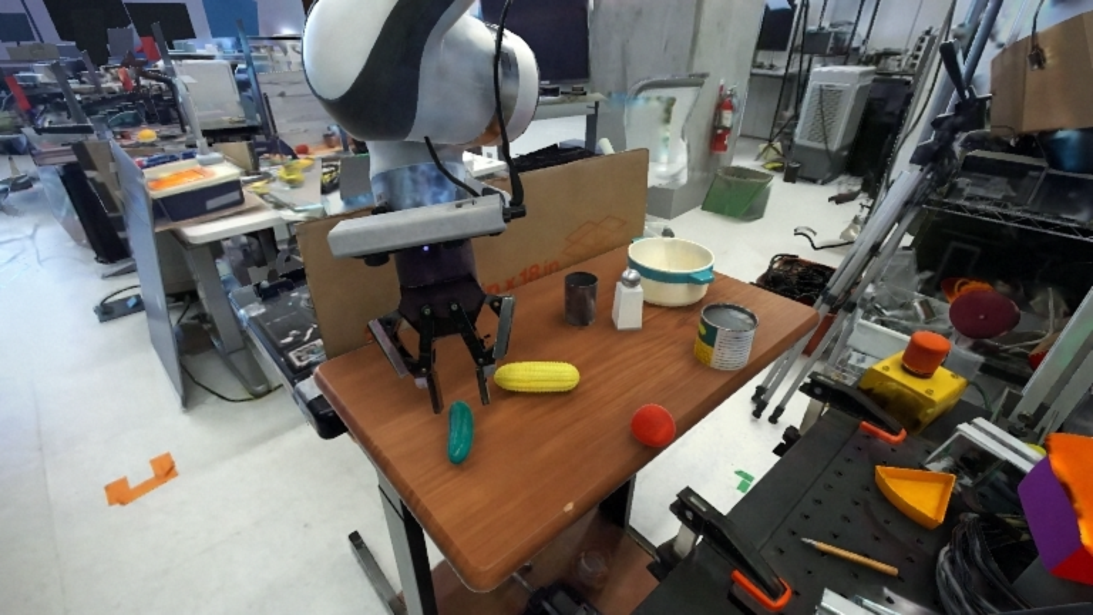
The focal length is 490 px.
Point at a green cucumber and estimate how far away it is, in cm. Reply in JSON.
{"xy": [460, 426], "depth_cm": 46.2}
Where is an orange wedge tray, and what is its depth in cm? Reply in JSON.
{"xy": [905, 484], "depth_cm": 47.0}
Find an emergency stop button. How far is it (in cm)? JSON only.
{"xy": [904, 386], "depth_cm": 54.7}
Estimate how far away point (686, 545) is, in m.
0.439
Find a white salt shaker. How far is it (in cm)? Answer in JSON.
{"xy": [624, 313], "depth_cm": 63.9}
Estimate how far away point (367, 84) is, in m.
0.298
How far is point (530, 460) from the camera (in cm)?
45.6
